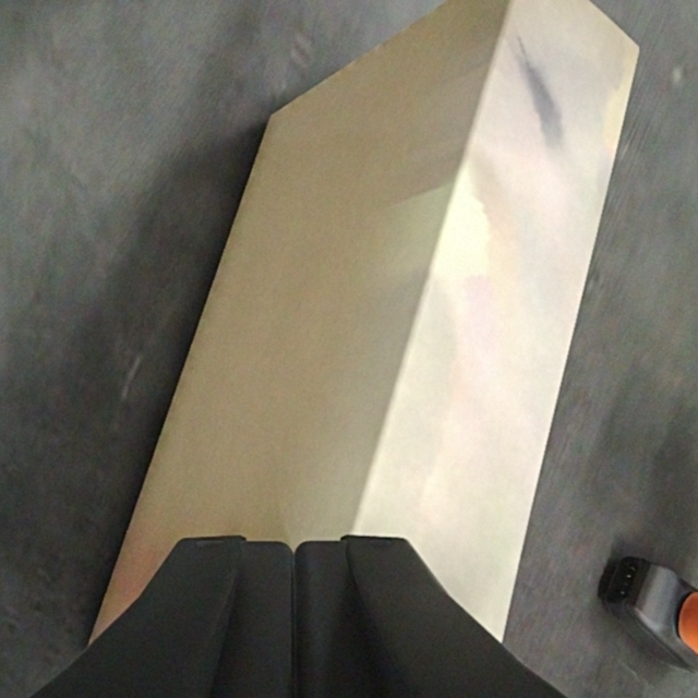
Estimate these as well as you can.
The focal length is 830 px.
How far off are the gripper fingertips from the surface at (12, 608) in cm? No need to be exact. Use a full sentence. Distance from the claw tips to the surface at (12, 608) is estimated at 24 cm.
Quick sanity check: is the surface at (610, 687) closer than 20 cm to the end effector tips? nope
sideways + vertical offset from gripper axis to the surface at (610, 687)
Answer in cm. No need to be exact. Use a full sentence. Move the gripper 18 cm to the right and 25 cm down.
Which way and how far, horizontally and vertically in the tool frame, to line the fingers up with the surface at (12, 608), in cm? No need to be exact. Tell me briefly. Move 10 cm to the left and 12 cm down.
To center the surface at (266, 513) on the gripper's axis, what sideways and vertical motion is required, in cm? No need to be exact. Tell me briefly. Go 1 cm to the left and 5 cm down.
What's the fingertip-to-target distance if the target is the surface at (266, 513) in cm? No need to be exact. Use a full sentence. The Euclidean distance from the gripper fingertips to the surface at (266, 513) is 14 cm.
